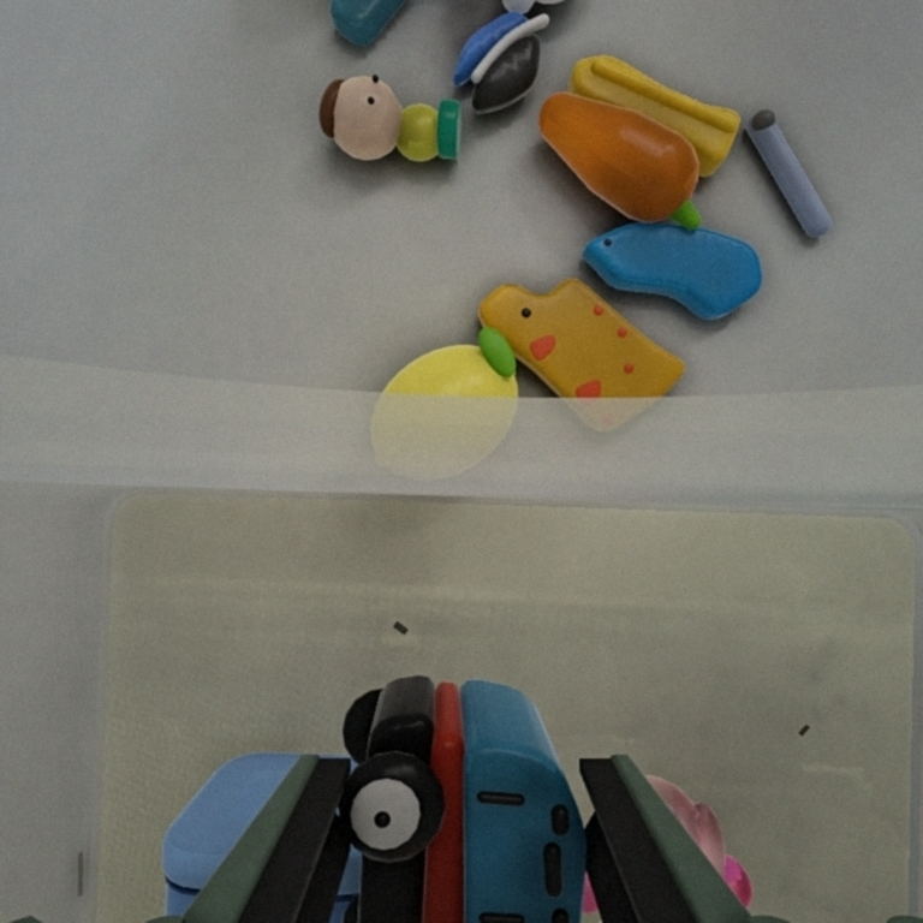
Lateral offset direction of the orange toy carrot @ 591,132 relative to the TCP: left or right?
right
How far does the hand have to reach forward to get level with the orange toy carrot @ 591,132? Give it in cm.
6.2
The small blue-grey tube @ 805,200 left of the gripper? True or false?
False
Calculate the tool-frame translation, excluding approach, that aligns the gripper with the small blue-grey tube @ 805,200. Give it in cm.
13.6 to the right and 18.6 up
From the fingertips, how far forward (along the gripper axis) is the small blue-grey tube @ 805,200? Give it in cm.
7.8
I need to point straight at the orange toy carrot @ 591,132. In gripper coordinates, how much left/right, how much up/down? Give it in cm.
4.7 to the right and 20.3 up
